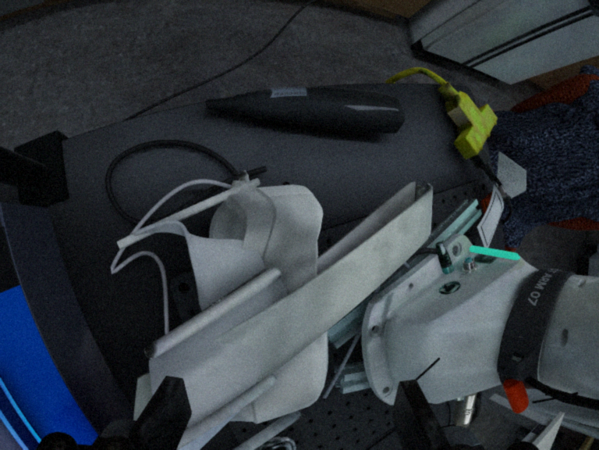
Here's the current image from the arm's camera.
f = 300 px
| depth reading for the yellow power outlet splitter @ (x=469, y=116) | 0.358 m |
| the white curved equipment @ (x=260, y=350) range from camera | 0.178 m |
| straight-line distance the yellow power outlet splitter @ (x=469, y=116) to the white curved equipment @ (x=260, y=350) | 0.398 m |
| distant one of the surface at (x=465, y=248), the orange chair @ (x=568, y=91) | The orange chair @ (x=568, y=91) |
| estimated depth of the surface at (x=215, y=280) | 0.183 m |
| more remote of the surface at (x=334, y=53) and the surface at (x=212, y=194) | The surface at (x=334, y=53) |
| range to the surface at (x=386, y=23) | 1.270 m |
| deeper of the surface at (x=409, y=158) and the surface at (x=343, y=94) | The surface at (x=409, y=158) |
